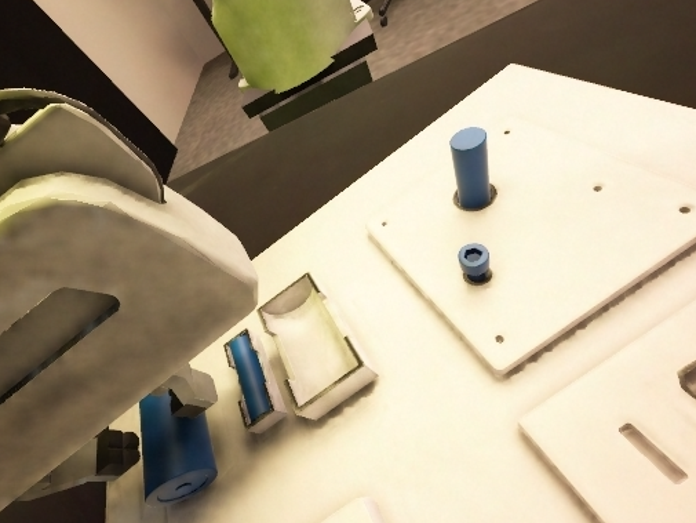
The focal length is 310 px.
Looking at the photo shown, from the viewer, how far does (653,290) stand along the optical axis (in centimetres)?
13.7

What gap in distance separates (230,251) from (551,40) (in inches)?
11.19

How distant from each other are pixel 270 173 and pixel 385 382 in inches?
8.99

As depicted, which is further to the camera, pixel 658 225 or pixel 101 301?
pixel 658 225

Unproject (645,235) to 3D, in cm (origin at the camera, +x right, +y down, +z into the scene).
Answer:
(12.1, -1.1, 14.0)

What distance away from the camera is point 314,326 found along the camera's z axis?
18.5 cm

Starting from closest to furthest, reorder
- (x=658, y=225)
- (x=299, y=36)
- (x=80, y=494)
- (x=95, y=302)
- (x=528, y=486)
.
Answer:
(x=95, y=302) → (x=528, y=486) → (x=658, y=225) → (x=80, y=494) → (x=299, y=36)

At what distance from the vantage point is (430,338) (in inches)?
6.22

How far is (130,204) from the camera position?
0.076 metres

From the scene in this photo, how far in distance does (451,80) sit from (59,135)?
278 millimetres

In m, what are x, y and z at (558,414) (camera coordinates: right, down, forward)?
(0.075, 0.055, 0.119)

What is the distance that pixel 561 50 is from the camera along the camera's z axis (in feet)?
0.777

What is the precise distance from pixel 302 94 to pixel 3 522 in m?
0.460

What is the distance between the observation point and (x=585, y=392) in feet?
0.394

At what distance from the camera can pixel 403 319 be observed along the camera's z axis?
0.168m

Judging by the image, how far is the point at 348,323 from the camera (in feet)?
0.587

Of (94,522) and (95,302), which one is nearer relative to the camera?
(95,302)
